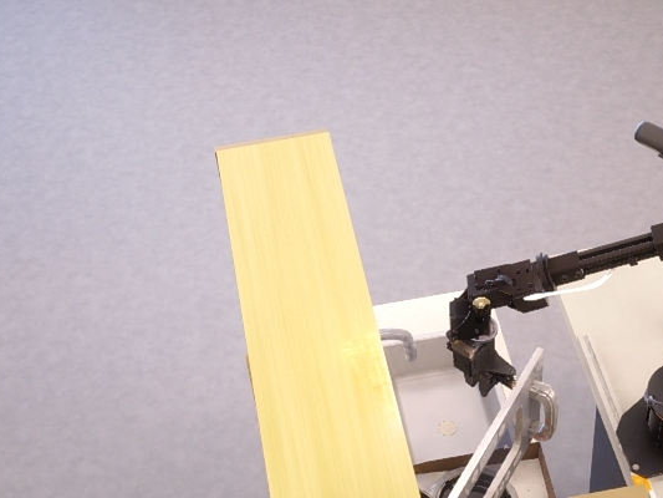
Which is further into the scene, the grey microwave door at pixel 494,446 or the tap spout at pixel 403,333? Answer: tap spout
Which is further into the scene, the spot at 465,249 or the spot at 575,481? Answer: spot at 465,249
Which is further into the scene, the spot at 83,189 or the spot at 249,432? Answer: spot at 83,189
What's the distance from my viewpoint to the spot at 564,155? Give it in metres. Digits only. Answer: 3.19
how far away is the spot at 204,362 from the camera in this shot
Give it in metres. Digits only. Answer: 2.83
